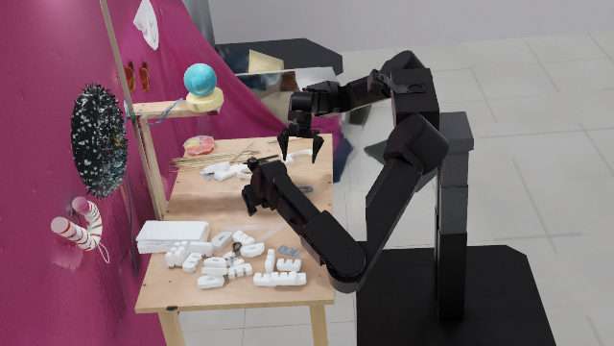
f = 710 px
How far away from the viewer does the wooden stand located at (151,169) sit? Reply in plain English.
In camera coordinates, the wooden stand located at (151,169) has a depth of 2.08 m.
In the actual world, point (358,284) is how far from the pale yellow disc located at (191,99)? Reply in plain English.
In the real scene, point (358,284) and the pale yellow disc located at (191,99) are separated by 0.72 m, point to point.
Range to the clear triangle ruler located at (276,228)? Reply in plain English.
From the viewpoint of this photo, the clear triangle ruler located at (276,228) is 2.06 m away.
What's the z-distance of the pale yellow disc located at (191,99) from the camera? Reply in plain English.
The camera is separated from the pale yellow disc located at (191,99) by 1.95 m.
